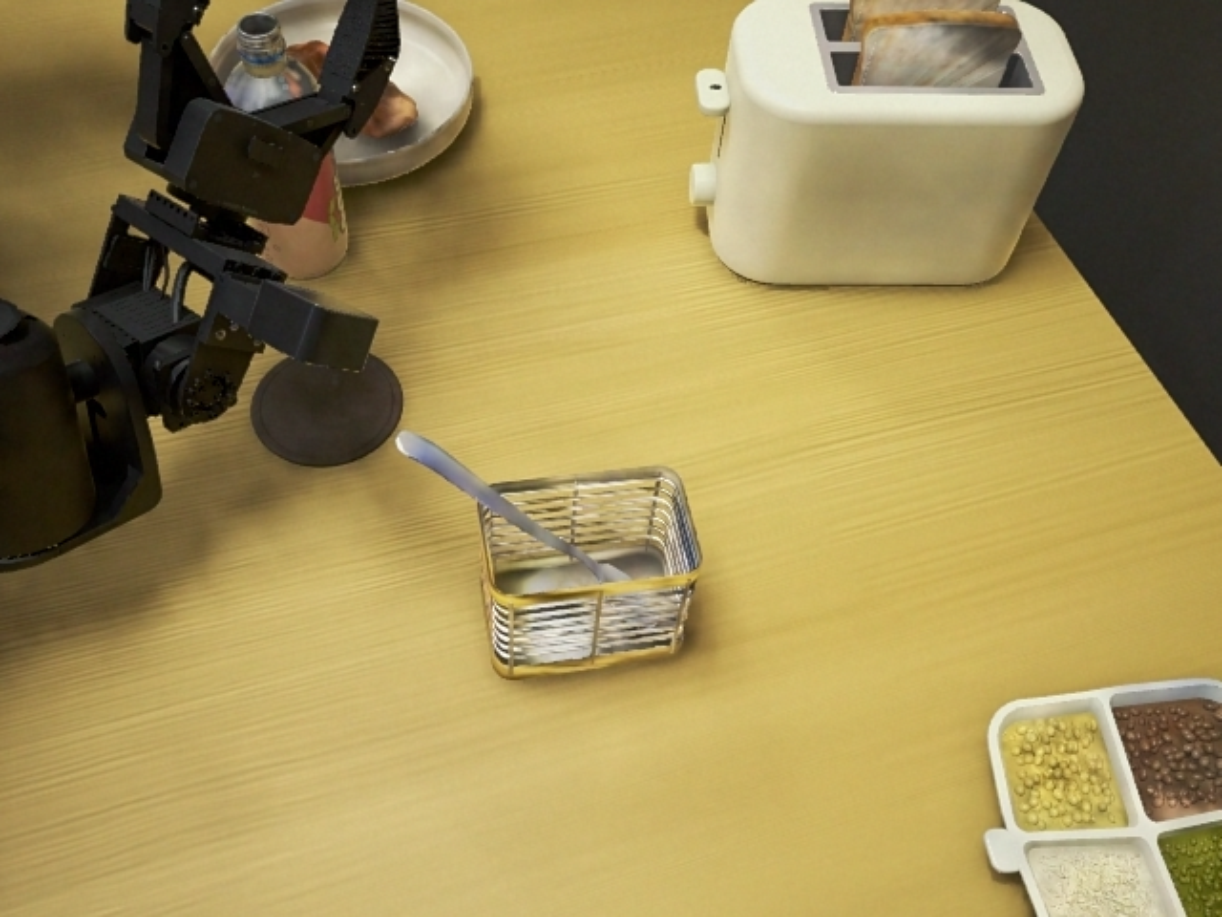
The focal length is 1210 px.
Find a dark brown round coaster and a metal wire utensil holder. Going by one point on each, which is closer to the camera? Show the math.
Dark brown round coaster: pixel (361, 409), depth ≈ 80.4 cm
Metal wire utensil holder: pixel (526, 612), depth ≈ 63.7 cm
Depths: 63.7 < 80.4
Closer to the camera: metal wire utensil holder
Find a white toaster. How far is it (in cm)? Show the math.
Pixel: (795, 191)
Edge pixels: (714, 143), (1063, 143)
Apparent span = 1063 − 714 = 349 px
Physical span ≈ 23.1 cm
Depth = focal length × physical span ÷ apparent span = 1210 × 23.1 ÷ 349 = 80.1 cm
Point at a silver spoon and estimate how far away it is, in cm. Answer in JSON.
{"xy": [482, 493], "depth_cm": 64.6}
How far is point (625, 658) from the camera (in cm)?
70.5
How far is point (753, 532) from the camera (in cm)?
77.2
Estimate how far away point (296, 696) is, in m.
0.690
